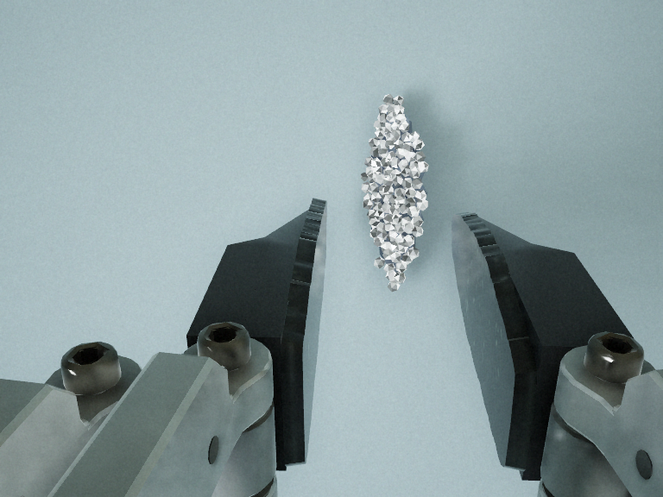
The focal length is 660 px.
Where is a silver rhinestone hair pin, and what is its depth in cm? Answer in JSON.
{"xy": [403, 173], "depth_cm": 14.0}
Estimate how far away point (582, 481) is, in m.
0.070
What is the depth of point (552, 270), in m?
0.092
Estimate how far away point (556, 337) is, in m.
0.076
